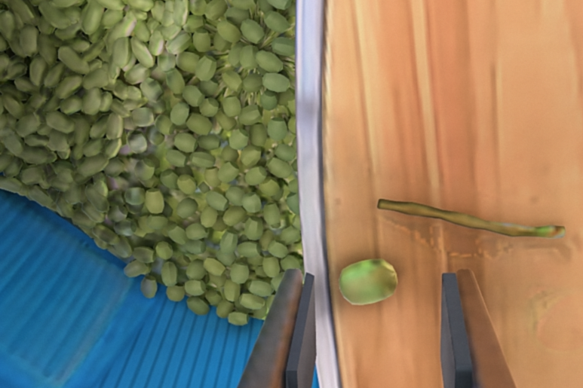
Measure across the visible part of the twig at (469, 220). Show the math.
True span ~ 4.3 cm
Endpoints: (377, 206), (563, 235)
Span in pixels = sqrt((563 - 377)**2 + (235 - 206)**2) = 188 px
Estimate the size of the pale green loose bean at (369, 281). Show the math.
True span ~ 1.4 cm
Endpoints: (339, 287), (396, 276)
Span in pixels = sqrt((396 - 339)**2 + (287 - 276)**2) = 58 px
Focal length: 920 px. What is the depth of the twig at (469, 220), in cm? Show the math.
Distance = focal length * true span / span in pixels = 920 * 4.3 / 188 = 21.0 cm
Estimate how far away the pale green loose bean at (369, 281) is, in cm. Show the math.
Distance = focal length * true span / span in pixels = 920 * 1.4 / 58 = 22.2 cm
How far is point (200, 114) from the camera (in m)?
0.504
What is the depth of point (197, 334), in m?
0.546
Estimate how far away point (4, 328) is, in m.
0.488
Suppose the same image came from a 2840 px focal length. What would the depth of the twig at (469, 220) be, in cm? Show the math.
Distance = focal length * true span / span in pixels = 2840 * 4.3 / 188 = 65.0 cm
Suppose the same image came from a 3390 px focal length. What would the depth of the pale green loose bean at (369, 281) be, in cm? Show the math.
Distance = focal length * true span / span in pixels = 3390 * 1.4 / 58 = 81.8 cm
